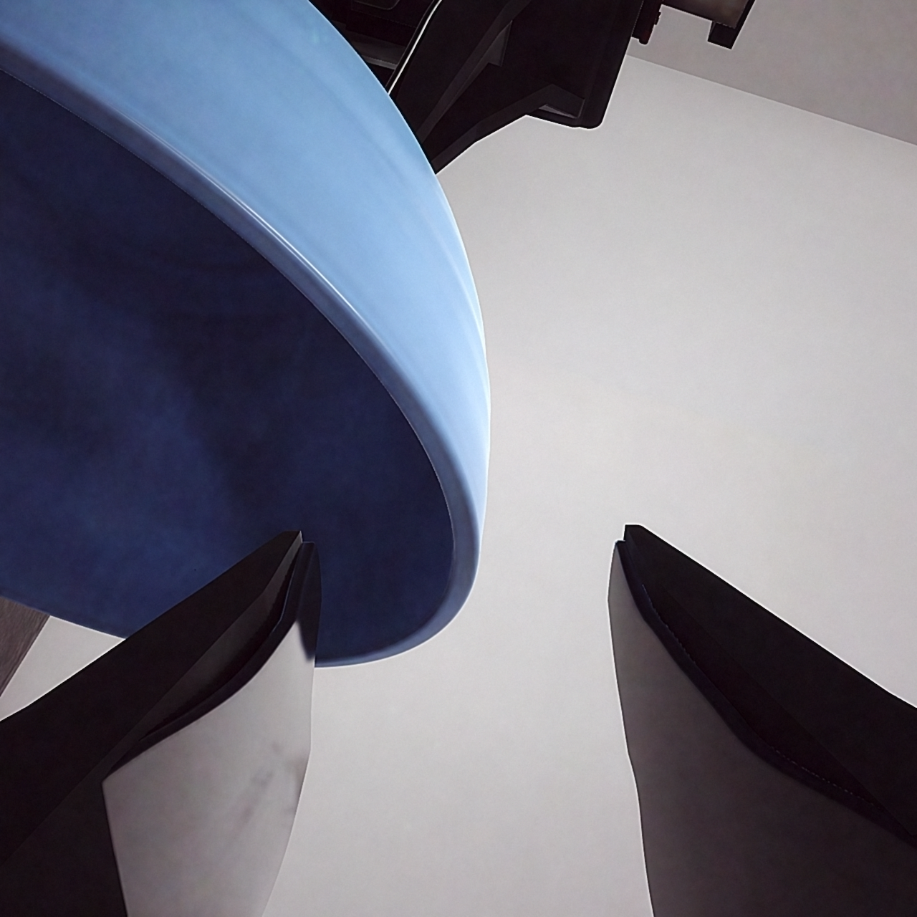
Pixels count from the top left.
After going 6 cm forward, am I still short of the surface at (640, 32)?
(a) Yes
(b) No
a

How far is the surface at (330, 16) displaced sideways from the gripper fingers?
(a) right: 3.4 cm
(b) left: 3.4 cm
b

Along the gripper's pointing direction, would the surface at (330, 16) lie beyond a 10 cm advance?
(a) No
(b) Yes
b

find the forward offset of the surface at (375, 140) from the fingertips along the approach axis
1.9 cm

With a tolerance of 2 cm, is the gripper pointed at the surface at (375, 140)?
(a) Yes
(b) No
b

